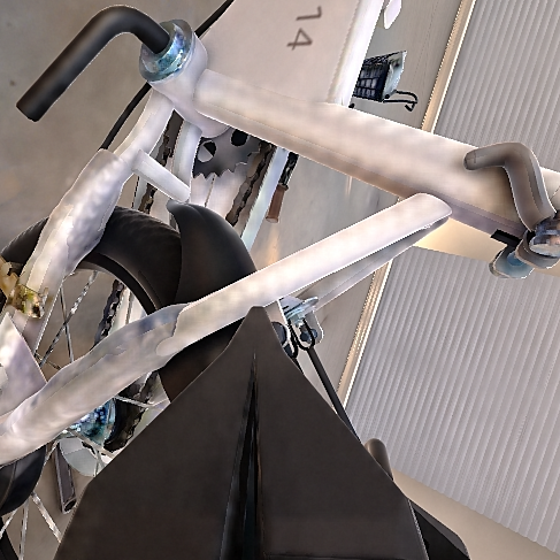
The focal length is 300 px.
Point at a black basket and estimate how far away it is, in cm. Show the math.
Location: (376, 73)
Endpoints: (383, 103), (397, 51)
Span in pixels = sqrt((397 - 383)**2 + (103 - 51)**2) = 54 px
Actual span ~ 17.1 cm
Distance = focal length * actual span / span in pixels = 300 * 17.1 / 54 = 95.0 cm
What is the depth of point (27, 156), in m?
0.306
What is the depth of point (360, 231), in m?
0.134
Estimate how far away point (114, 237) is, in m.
0.203
